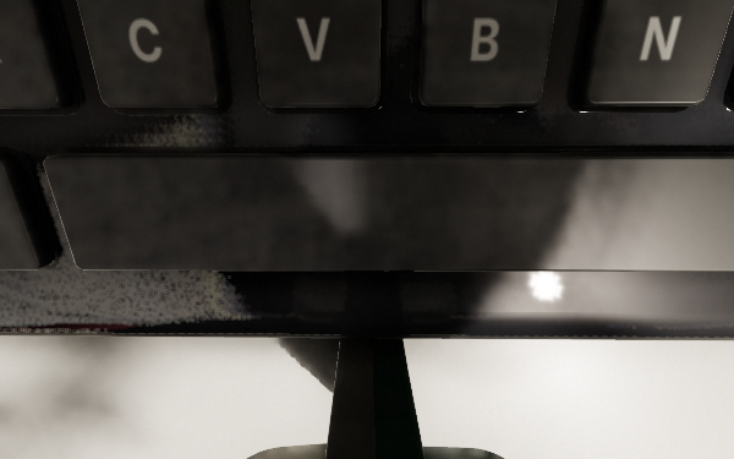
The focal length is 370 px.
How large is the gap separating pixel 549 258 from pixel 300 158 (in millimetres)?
36

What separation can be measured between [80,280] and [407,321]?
0.05 metres

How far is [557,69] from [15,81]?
0.211 feet

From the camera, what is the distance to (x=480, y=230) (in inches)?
1.93

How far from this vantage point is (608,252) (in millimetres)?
50

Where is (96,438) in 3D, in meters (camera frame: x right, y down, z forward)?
(-0.059, 0.046, 0.080)

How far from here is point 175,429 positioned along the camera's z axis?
0.08m

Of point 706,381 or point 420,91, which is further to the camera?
point 706,381

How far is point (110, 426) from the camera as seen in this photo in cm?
7.9

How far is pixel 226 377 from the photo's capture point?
0.07 m

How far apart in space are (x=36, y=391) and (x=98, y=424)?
0.01m

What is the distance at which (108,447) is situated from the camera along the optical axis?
0.08 meters

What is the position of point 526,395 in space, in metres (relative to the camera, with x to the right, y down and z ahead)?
(0.033, 0.035, 0.076)

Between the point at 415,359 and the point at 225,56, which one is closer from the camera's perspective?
the point at 225,56

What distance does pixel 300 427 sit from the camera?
0.258ft

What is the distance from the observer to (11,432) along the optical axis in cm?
7.9

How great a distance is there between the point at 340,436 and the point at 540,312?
35mm

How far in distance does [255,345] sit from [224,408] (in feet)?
0.06

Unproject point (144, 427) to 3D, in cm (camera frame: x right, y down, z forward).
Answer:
(-4.8, 4.3, 7.9)

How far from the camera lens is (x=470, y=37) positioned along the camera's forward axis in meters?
0.04

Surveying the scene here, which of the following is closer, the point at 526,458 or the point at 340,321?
the point at 340,321
